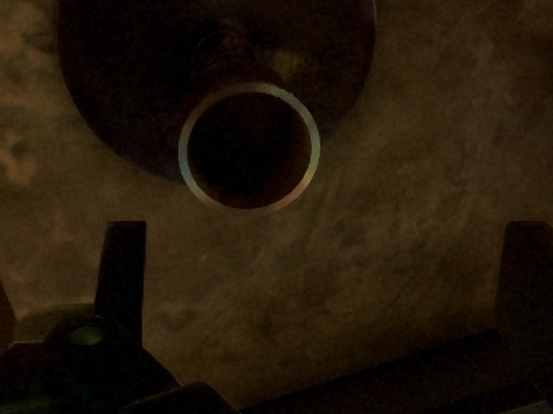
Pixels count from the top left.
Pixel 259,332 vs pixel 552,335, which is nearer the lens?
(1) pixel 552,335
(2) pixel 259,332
1
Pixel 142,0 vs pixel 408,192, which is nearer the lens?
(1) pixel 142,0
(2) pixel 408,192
1
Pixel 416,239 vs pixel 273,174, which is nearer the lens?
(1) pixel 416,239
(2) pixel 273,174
2
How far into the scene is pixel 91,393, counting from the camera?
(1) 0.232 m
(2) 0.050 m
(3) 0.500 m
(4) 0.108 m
4
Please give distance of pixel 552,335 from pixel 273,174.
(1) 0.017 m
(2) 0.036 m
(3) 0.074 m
3
